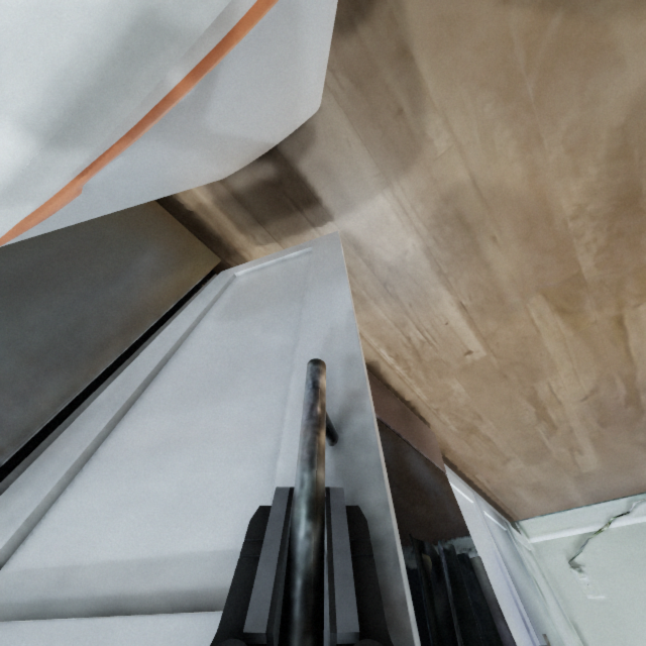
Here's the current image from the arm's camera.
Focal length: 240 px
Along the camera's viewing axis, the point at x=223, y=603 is 98 millimeters out.
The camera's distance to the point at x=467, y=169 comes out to 554 millimeters.
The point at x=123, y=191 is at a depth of 208 millimeters.
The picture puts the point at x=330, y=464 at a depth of 121 millimeters.
